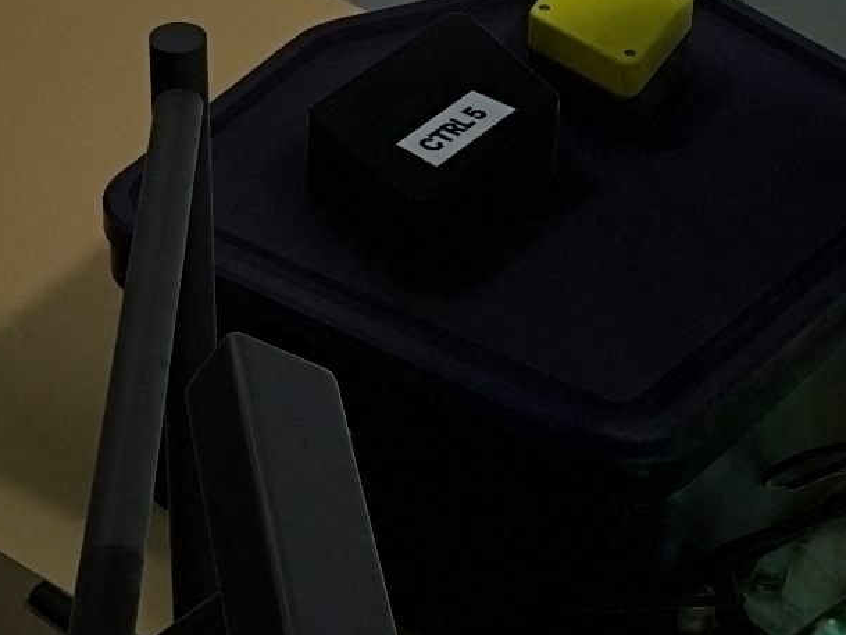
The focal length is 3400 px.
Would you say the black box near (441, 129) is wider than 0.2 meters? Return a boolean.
false

